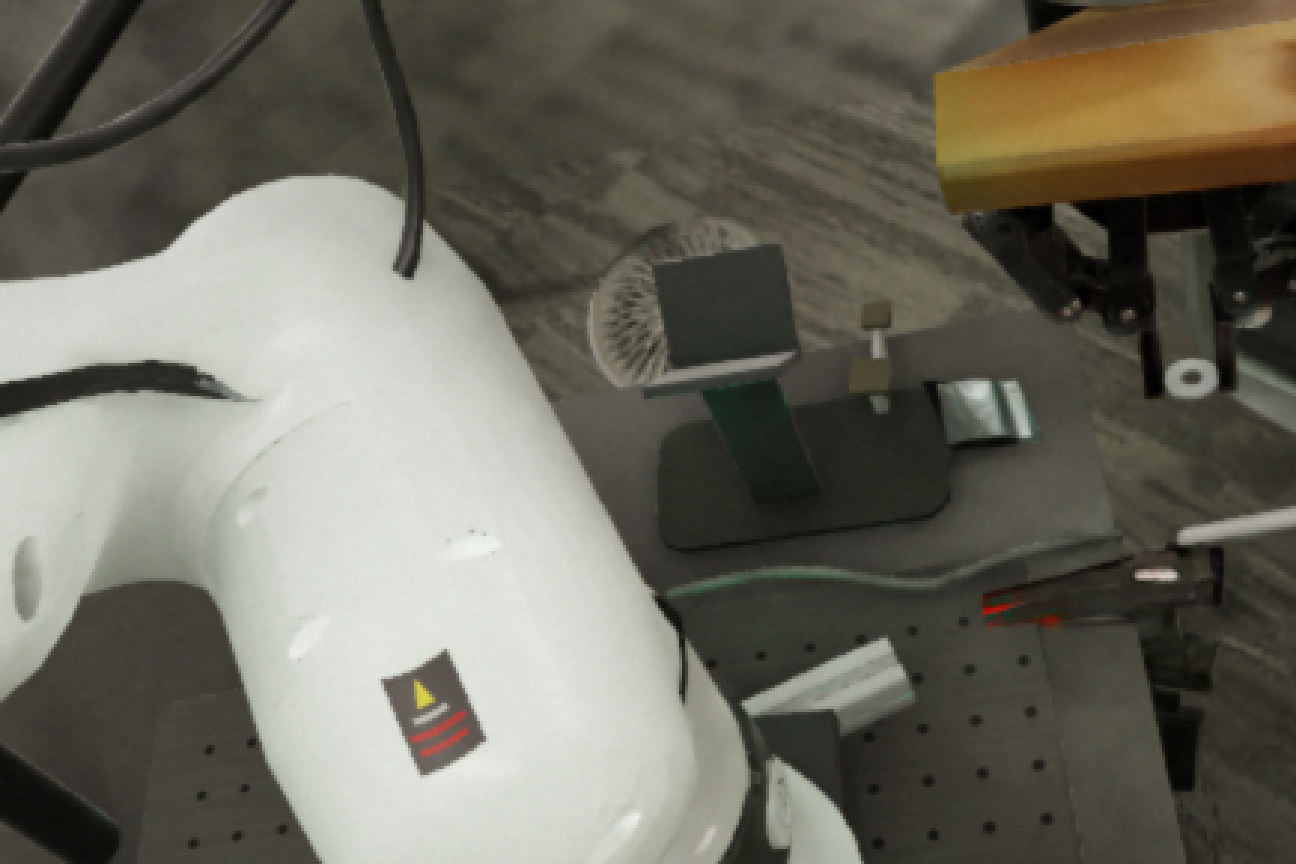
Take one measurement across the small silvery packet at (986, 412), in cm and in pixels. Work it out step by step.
True size ~ 4.9 cm
Edges: (935, 416), (1030, 409)
Apparent size = sqrt((1030 - 935)**2 + (416 - 409)**2) = 95 px
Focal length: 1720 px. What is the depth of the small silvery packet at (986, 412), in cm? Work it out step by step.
Distance from the camera = focal length * true size / apparent size = 1720 * 4.9 / 95 = 88.7 cm
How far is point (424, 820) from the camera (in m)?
0.39
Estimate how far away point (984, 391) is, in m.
0.91
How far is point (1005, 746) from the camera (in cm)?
78.2
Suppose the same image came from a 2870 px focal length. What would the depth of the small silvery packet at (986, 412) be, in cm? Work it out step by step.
Distance from the camera = focal length * true size / apparent size = 2870 * 4.9 / 95 = 148.0 cm
